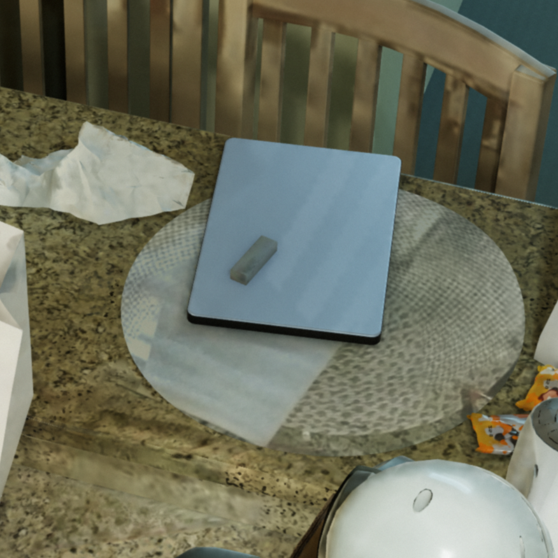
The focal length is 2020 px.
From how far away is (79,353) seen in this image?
203.7 cm

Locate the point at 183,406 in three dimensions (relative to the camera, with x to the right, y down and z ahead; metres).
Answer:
(-0.094, 0.125, 1.987)

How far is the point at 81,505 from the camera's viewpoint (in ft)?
6.69

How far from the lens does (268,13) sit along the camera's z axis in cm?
241.1

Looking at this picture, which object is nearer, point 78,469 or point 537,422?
point 537,422

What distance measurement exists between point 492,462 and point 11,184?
0.60m

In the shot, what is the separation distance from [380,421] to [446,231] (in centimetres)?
29.9

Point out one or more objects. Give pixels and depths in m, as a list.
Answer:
- laptop [339, 239]: 2.155 m
- round woven placemat [425, 341]: 2.063 m
- small block [242, 267]: 2.094 m
- crumpled paper [100, 190]: 2.124 m

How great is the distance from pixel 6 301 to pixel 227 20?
28.89 inches

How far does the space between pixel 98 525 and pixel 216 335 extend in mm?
226

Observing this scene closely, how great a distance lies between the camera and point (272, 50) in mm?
2449

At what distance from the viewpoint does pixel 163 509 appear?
80.28 inches

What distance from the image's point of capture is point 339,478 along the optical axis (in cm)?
192.8

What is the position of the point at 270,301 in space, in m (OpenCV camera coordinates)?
(-0.009, 0.023, 2.078)

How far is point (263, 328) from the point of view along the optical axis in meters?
2.06

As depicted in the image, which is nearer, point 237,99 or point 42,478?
point 42,478

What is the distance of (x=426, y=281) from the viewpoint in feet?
6.99
